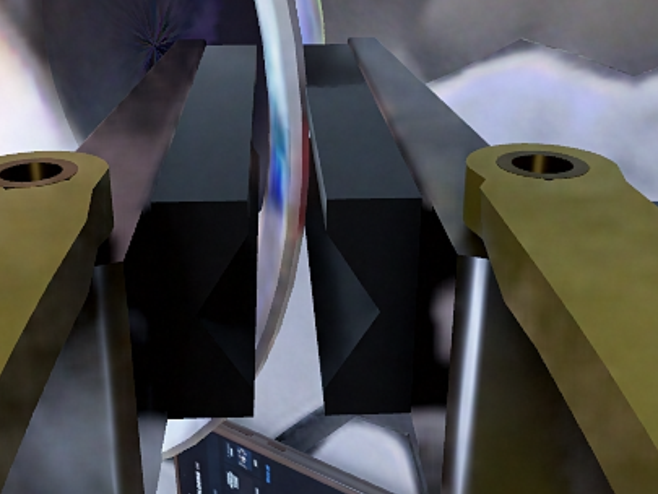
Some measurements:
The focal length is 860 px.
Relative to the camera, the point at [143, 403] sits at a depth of 0.061 m.
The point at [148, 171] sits 0.070 m from the camera.
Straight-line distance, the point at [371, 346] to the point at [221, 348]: 0.013 m.
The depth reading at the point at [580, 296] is 0.039 m.
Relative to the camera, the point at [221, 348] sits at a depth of 0.072 m.
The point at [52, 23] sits 0.197 m from the camera.
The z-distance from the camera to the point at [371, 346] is 0.073 m.
